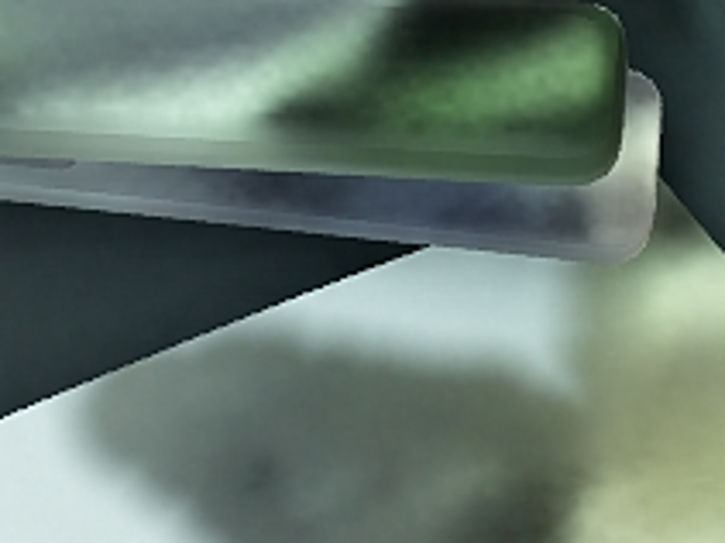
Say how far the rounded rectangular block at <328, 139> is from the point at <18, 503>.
7.6 cm.

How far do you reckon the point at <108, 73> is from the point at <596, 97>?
7.4 cm.

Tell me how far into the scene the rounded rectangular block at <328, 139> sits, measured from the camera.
41.8 cm.

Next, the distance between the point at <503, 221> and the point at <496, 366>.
2.3 cm.

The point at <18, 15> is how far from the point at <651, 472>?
12.1 cm.

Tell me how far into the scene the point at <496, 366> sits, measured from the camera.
44.6 cm.

